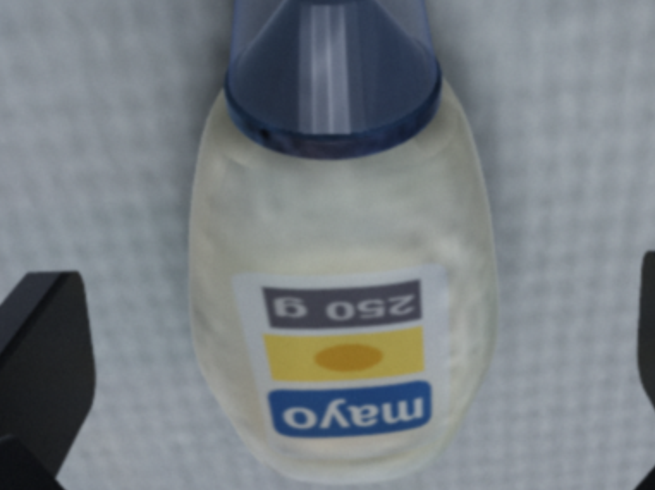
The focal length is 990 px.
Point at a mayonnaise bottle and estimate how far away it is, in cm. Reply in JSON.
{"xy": [299, 349], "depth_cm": 22.9}
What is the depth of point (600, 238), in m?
0.270
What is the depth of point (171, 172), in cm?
24.9
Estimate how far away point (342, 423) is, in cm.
24.8
